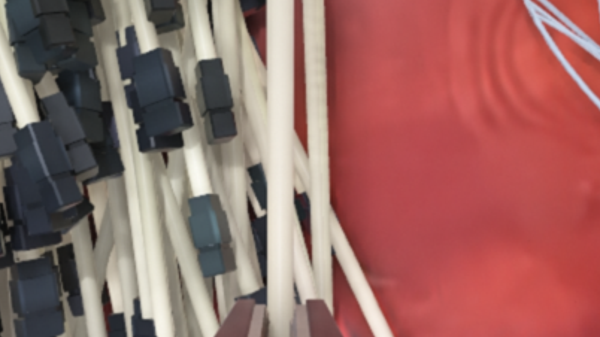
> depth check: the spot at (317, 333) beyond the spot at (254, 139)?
No.
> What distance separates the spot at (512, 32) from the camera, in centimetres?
Approximately 21.8 cm.
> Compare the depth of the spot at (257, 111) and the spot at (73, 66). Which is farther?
The spot at (257, 111).
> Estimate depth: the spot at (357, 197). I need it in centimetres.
Approximately 21.8 cm.
